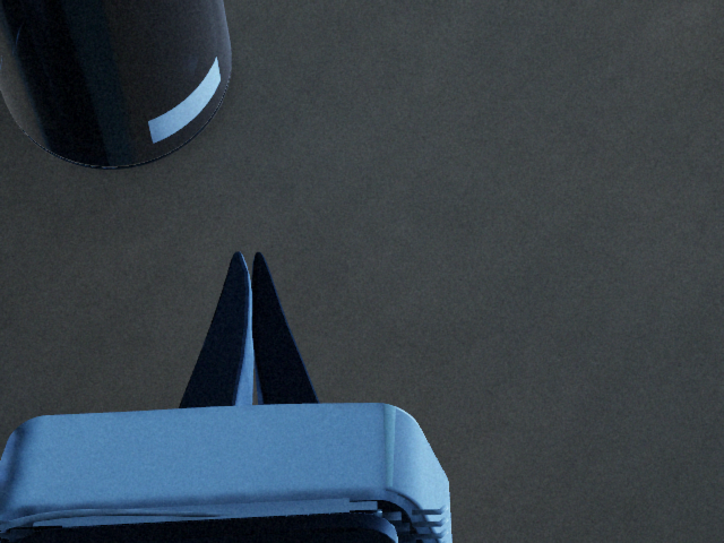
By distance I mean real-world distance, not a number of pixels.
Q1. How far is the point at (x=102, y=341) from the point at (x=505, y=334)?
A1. 4.4 inches

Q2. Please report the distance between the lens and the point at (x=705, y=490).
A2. 29.1 inches

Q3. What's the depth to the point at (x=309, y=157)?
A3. 30.3 inches

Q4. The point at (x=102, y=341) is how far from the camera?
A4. 29.7 inches

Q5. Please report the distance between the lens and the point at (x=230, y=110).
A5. 30.5 inches

